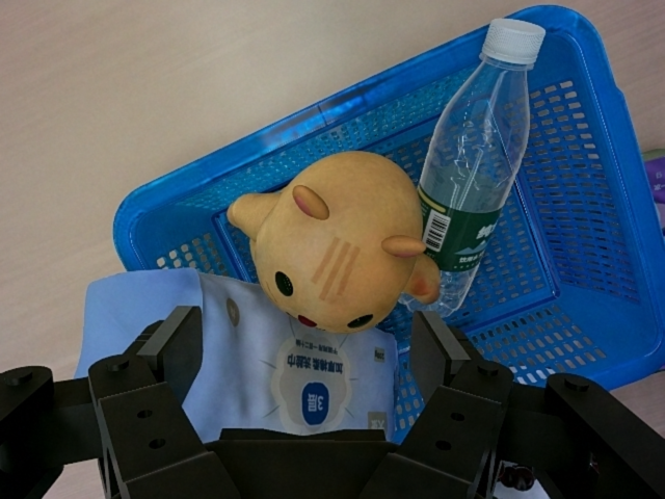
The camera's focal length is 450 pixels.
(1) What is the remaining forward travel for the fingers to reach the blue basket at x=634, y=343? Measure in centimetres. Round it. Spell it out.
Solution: sixteen centimetres
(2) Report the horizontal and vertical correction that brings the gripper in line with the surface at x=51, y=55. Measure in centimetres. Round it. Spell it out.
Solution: twenty-three centimetres left and thirteen centimetres up
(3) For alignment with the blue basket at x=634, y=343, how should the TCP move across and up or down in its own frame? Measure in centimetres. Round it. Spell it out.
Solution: twenty-four centimetres right and nine centimetres down
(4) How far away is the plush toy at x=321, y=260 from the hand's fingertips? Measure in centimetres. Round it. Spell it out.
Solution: seven centimetres
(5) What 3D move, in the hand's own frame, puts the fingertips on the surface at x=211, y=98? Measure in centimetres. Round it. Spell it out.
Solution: nine centimetres left, ten centimetres up and twenty-eight centimetres forward
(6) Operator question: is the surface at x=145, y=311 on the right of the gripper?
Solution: nope
